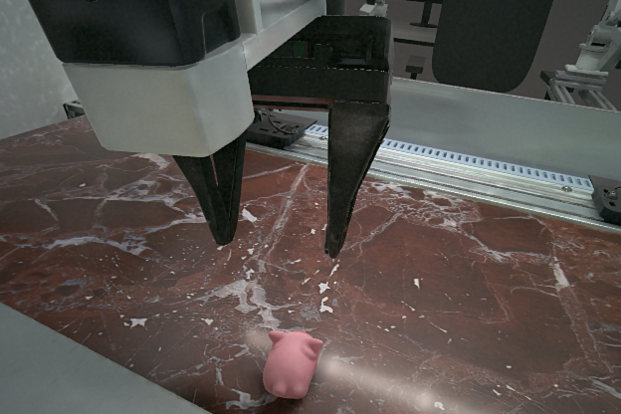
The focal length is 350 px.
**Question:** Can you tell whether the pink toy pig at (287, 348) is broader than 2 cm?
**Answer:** yes

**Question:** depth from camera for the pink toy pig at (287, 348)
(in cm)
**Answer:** 21.6

